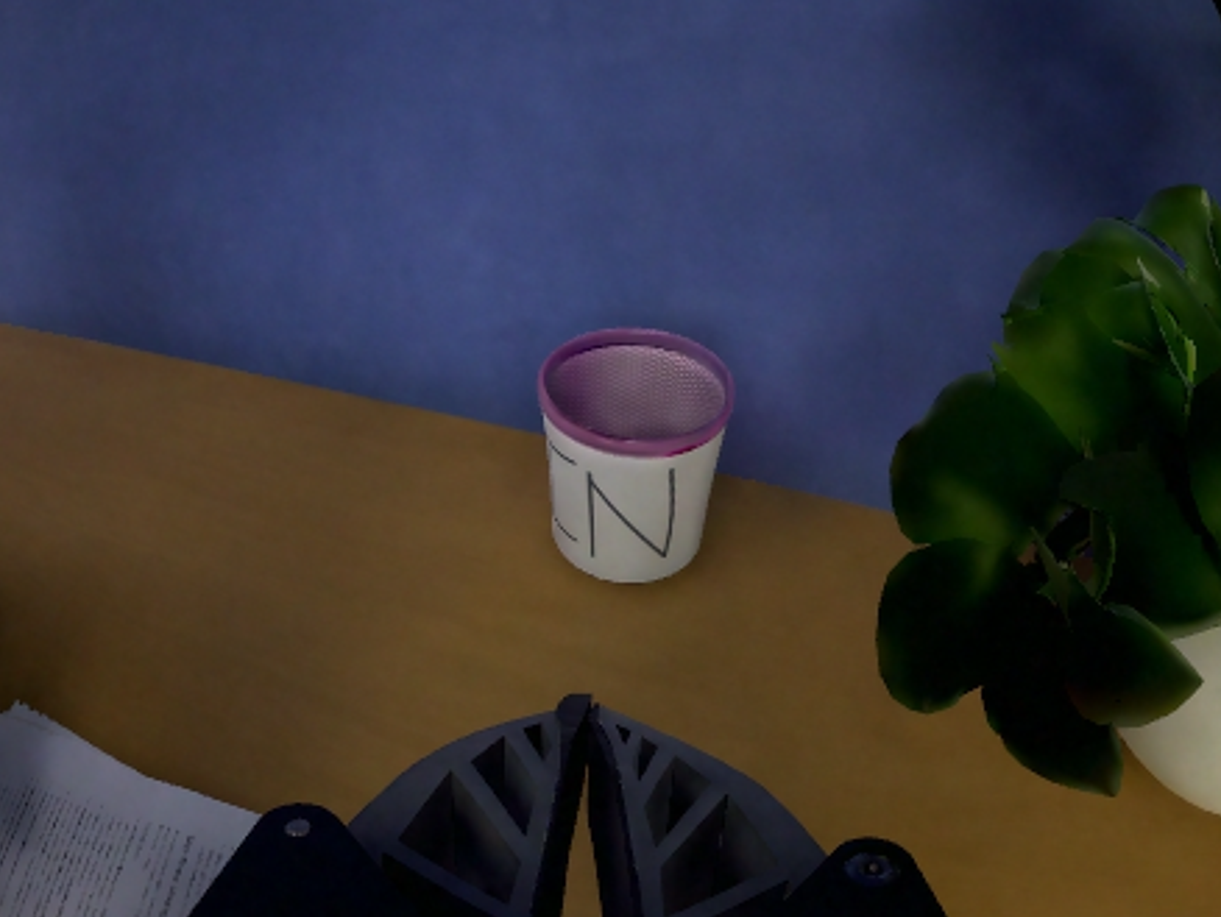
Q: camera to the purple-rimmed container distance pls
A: 37.9 cm
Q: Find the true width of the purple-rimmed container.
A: 7.6 cm
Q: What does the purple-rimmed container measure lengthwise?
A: 12.5 cm
